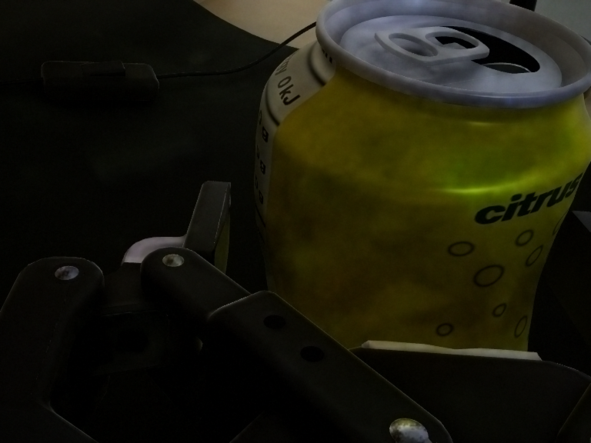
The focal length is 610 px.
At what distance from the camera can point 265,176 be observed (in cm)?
13.0

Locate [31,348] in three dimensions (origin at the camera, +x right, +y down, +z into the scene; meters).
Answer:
(-0.039, 0.019, 0.091)

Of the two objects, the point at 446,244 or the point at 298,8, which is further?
the point at 298,8

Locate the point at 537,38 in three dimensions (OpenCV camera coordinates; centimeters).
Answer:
(5.2, -3.9, 13.2)

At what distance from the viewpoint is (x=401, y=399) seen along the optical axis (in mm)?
82

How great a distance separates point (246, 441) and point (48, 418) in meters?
0.03

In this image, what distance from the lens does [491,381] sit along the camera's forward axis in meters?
0.10

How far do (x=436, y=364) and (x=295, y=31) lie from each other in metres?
0.39

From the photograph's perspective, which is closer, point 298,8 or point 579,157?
point 579,157

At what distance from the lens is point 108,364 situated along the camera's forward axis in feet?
0.38

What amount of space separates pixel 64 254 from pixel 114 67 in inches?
4.78

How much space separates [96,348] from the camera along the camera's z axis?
0.366 feet

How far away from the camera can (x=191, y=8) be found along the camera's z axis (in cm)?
42.6

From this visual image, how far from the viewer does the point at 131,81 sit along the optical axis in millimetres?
322

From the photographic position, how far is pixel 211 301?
0.10 meters

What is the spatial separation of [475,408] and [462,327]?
2.02 inches

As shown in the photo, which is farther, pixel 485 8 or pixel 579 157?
pixel 485 8
